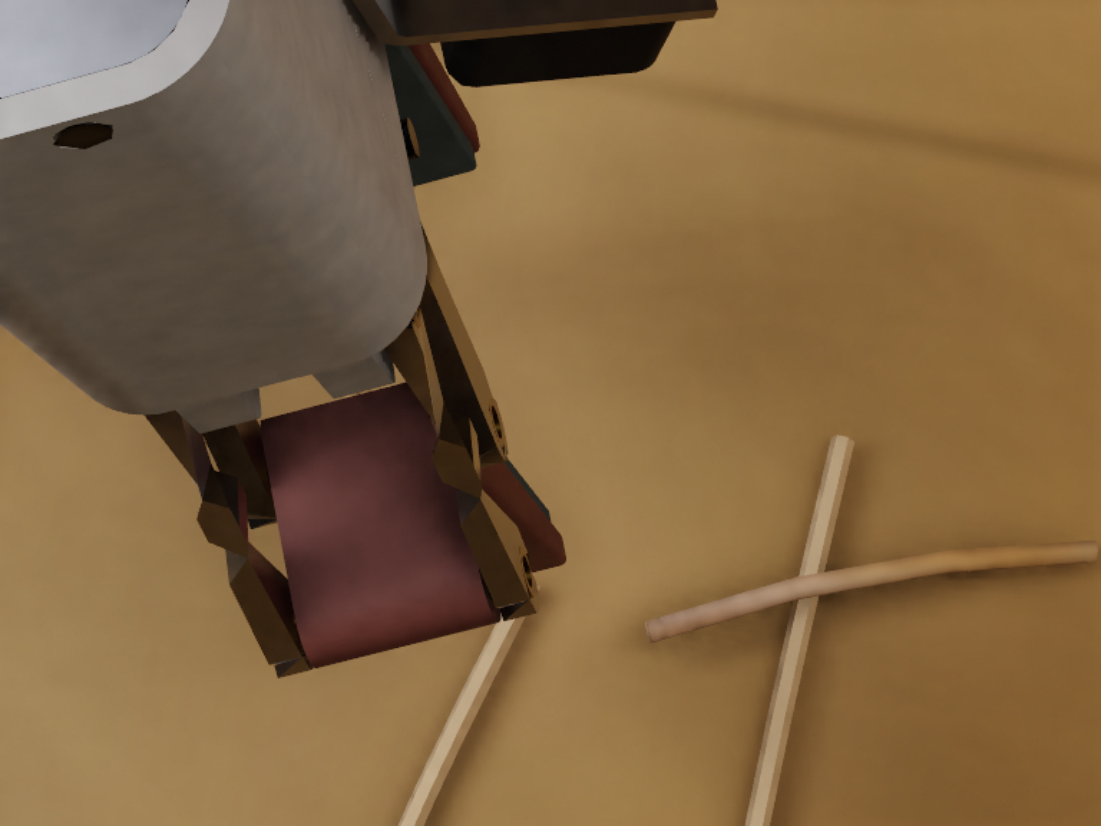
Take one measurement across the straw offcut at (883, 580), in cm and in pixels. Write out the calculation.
True size ~ 6.6 cm
Endpoints: (645, 624), (1096, 541)
Size in pixels = sqrt((1096 - 645)**2 + (624 - 541)**2) = 459 px
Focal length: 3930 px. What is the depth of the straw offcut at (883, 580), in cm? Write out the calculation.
Depth = focal length * true size / size in pixels = 3930 * 6.6 / 459 = 56.5 cm
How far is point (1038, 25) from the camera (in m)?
0.590
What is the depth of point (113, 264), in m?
0.365
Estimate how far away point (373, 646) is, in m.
0.450
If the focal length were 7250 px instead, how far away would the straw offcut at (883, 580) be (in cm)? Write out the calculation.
Depth = focal length * true size / size in pixels = 7250 * 6.6 / 459 = 104.2 cm
